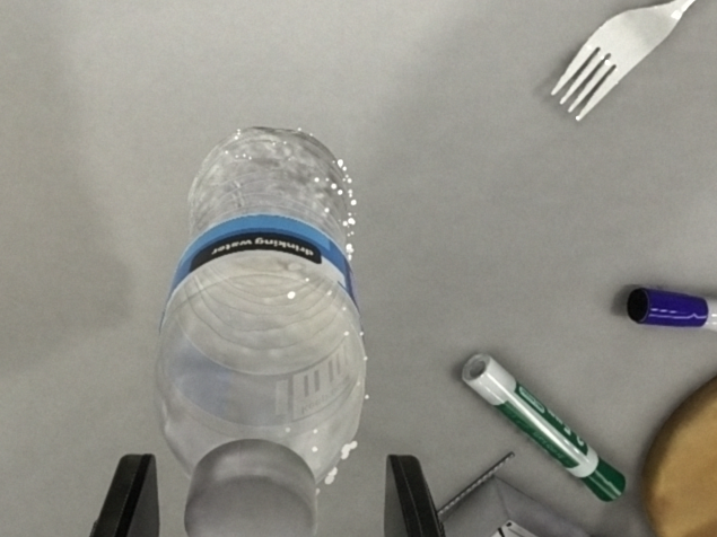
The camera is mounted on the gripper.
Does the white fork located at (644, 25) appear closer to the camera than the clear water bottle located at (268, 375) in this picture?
No
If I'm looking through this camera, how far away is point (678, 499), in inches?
It's roughly 16.9 inches from the lens.
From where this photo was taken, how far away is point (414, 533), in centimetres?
13.5 centimetres.
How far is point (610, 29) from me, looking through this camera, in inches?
12.5 inches from the camera.
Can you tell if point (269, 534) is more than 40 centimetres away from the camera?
No
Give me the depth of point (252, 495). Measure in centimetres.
It's about 16.0 centimetres away.
